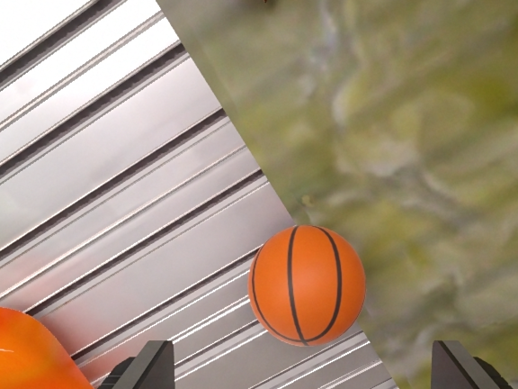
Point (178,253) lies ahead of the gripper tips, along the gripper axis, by 4 inches.
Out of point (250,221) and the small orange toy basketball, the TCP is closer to the small orange toy basketball.
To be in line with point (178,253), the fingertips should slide 3 inches left.
